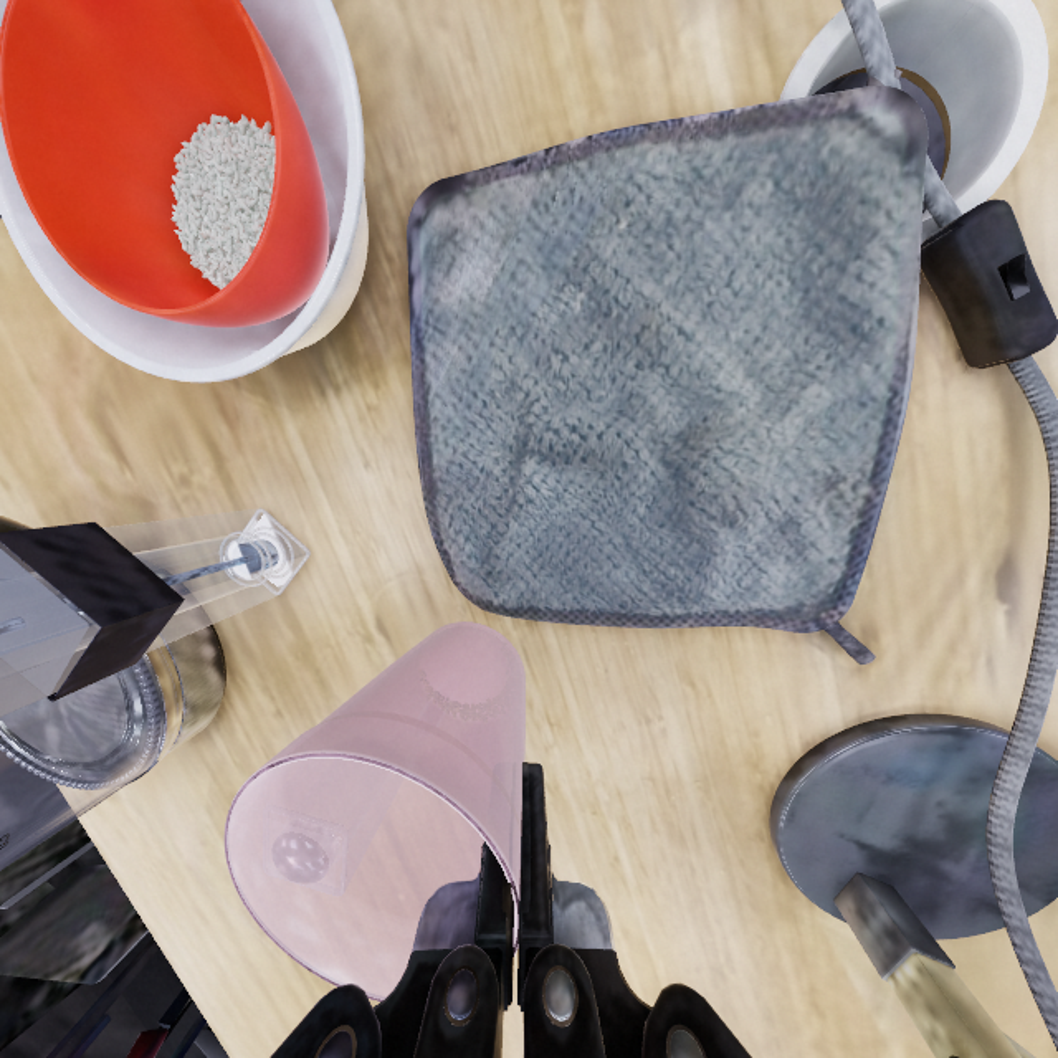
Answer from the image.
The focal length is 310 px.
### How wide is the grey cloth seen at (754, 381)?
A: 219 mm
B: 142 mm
A

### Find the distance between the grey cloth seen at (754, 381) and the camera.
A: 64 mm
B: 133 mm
B

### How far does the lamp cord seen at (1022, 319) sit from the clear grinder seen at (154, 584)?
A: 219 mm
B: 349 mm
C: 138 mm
B

